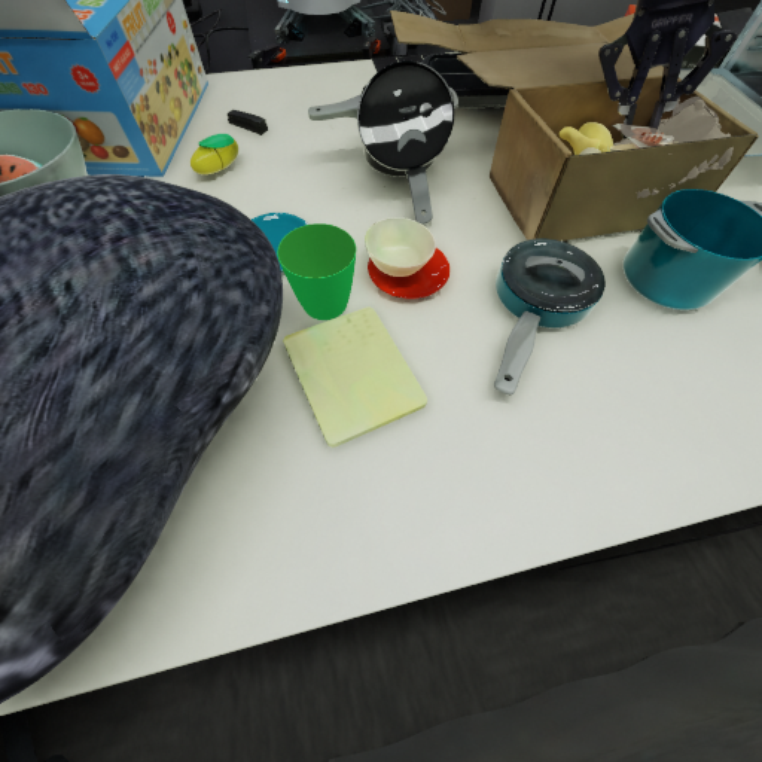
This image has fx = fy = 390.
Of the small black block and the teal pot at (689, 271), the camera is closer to the teal pot.
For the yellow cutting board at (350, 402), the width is 107 millimetres.
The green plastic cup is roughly 75 millimetres across.
